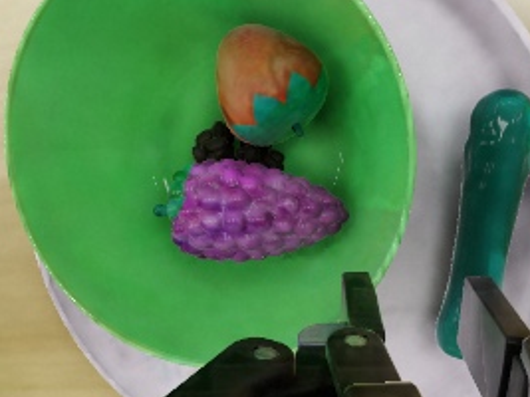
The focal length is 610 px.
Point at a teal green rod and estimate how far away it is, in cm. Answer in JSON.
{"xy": [483, 233], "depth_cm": 23.8}
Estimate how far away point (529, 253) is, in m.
0.257
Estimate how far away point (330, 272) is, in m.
0.249
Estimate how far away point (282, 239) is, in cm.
25.2
